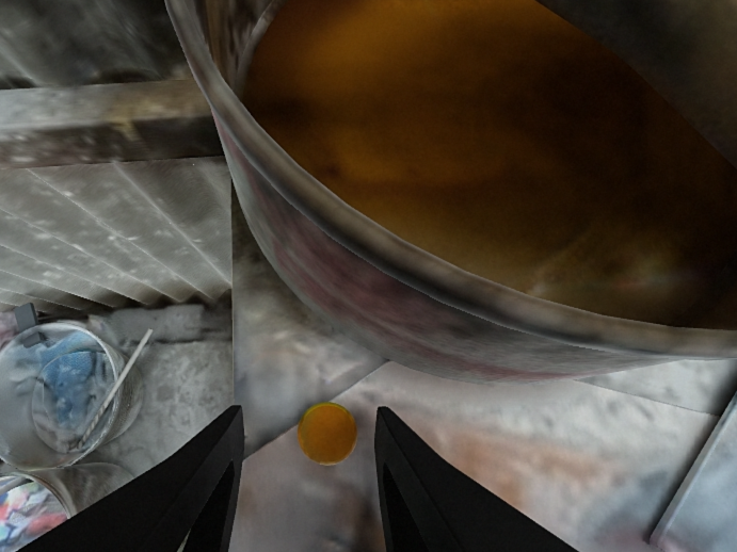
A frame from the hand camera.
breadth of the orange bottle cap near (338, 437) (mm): 17
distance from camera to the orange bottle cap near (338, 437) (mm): 119
